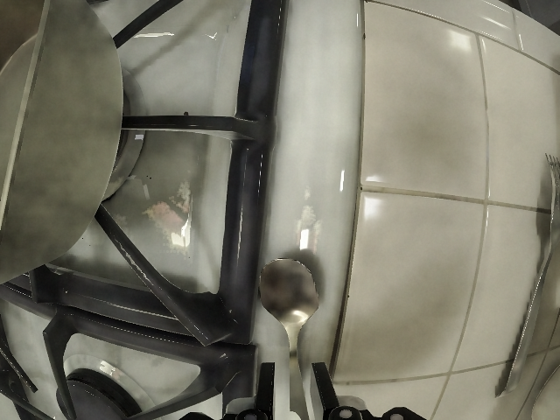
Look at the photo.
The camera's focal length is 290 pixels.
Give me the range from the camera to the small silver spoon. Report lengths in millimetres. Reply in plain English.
143 millimeters, roughly.

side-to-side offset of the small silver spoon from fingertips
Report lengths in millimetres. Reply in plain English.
It comes to 6 millimeters to the left.

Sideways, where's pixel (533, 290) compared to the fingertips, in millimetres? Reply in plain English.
168 millimeters to the right.

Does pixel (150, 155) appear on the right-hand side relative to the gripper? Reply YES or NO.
NO

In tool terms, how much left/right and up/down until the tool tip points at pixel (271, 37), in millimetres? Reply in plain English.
11 millimeters to the left and 174 millimeters up.

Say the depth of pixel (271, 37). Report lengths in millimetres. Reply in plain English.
130 millimeters from the camera.

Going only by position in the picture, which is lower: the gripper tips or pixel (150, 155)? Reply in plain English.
The gripper tips are lower in the picture.

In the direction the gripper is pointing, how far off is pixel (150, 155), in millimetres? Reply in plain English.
About 44 millimeters, forward only.

